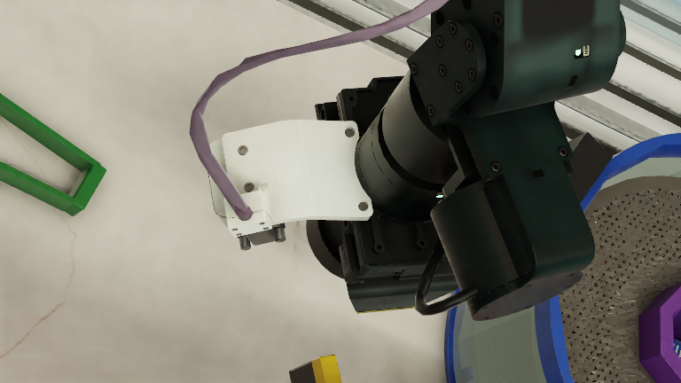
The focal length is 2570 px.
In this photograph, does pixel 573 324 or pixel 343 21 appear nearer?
pixel 573 324

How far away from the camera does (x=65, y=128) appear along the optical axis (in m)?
1.399

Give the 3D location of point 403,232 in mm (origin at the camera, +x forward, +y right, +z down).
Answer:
(1292, 31, 21)

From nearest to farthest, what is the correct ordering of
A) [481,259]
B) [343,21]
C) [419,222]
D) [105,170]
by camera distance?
[481,259] < [419,222] < [105,170] < [343,21]

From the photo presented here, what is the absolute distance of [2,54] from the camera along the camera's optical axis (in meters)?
1.393

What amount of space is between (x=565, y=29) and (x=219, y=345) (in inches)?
13.80

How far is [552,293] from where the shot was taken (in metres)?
1.219

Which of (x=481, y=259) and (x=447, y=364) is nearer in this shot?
(x=481, y=259)

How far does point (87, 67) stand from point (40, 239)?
10.4 centimetres

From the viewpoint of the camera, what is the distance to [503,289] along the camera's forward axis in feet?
3.869

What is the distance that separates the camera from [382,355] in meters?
1.453

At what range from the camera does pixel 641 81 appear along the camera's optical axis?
5.214 feet

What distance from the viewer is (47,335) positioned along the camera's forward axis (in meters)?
1.362

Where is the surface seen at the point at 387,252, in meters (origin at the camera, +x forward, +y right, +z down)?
(1.287, 0.024, 0.030)

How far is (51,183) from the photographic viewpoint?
1387 mm

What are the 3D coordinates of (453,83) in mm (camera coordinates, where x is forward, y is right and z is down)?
(1153, 51, -48)

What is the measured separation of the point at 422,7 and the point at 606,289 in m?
0.377

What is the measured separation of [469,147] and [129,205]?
0.288 m

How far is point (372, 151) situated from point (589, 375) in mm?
230

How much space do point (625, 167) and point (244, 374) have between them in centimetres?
24.0

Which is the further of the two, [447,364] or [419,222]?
[447,364]

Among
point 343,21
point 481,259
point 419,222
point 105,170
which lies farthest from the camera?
point 343,21

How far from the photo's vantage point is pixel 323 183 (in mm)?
1280
